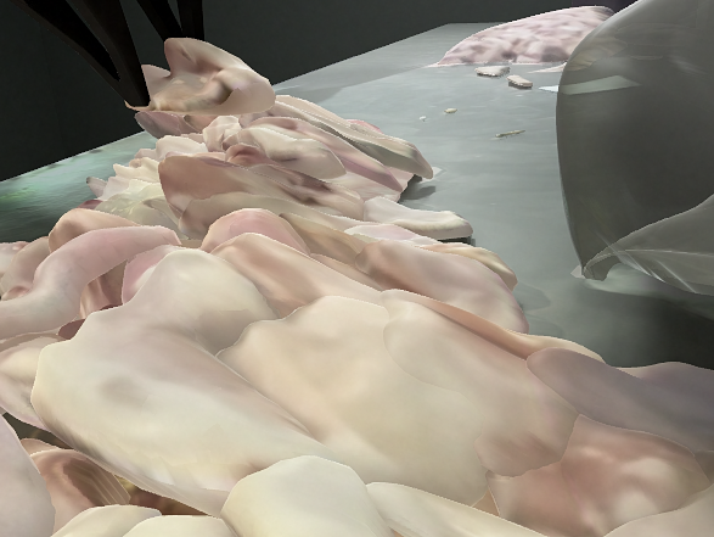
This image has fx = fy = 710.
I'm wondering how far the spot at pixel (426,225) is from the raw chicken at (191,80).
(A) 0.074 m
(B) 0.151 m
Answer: B
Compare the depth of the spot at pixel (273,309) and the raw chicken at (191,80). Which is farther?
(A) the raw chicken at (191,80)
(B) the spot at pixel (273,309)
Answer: A
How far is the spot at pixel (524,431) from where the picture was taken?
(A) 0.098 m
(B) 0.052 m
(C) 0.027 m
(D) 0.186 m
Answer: D
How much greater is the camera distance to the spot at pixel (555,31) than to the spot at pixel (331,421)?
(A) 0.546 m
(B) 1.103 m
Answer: B
